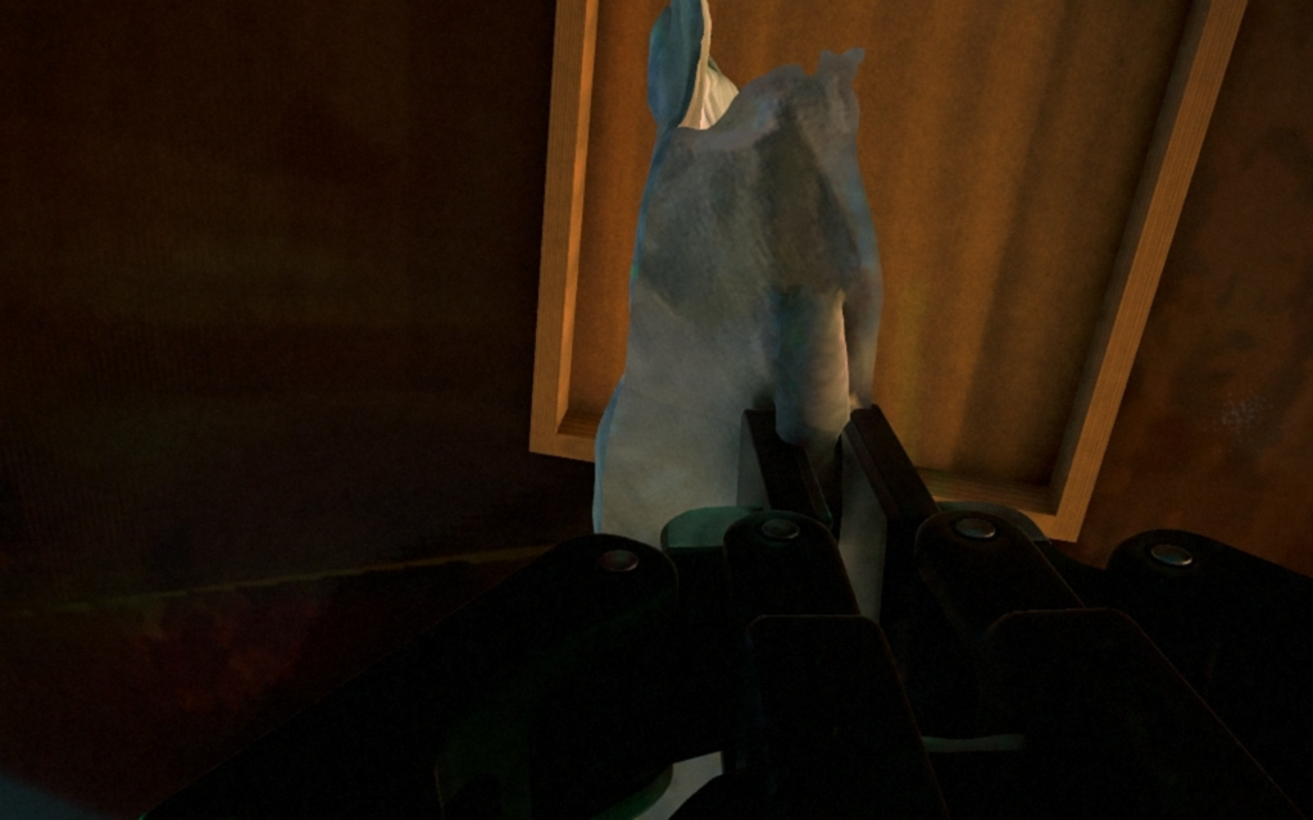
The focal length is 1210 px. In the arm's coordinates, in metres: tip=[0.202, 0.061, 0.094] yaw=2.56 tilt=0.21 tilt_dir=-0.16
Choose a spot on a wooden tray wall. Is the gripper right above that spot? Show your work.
Wooden tray wall: pixel (1176, 123)
Spot straight below the gripper: (835, 137)
Gap right in the image ≈ 0.086 m
Gap up in the image ≈ 0.012 m
Image right, in the arm's axes = (cos(yaw), sin(yaw)) = (cos(2.56), sin(2.56)) = (-0.836, 0.549)
Image up, in the arm's axes = (-sin(yaw), cos(yaw)) = (-0.549, -0.836)
Move = gap right · image right + gap up · image up = 0.086 · (-0.836, 0.549) + 0.012 · (-0.549, -0.836) = (-0.078, 0.037) m
Goal = tip + move = (0.202, 0.061) + (-0.078, 0.037) = (0.124, 0.098) m
Distance to move = √((-0.078)² + 0.037²) = 0.086 m
Lined up (within 0.02 m)? 0.086 ≥ 0.02, so no
